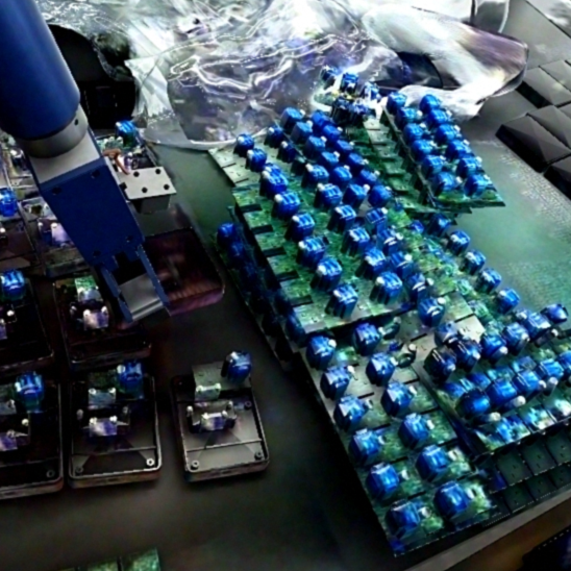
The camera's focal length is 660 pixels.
Point [203, 217] lies at roughly 75.1 cm from the camera.
A string stretched from point [127, 511] to point [26, 249] would measure 28.0 cm.
Measured in 3D, the distance from the panel at pixel [509, 404] to point [72, 493] is 36.2 cm.
From where the picture was taken, the panel at pixel [509, 404] is about 54.4 cm away.
The distance of point [275, 311] from point [29, 26] is about 34.2 cm.
The direct distance between point [203, 217] and point [224, 521] works out to 34.5 cm.
The image puts point [224, 521] at a depth of 54.4 cm.
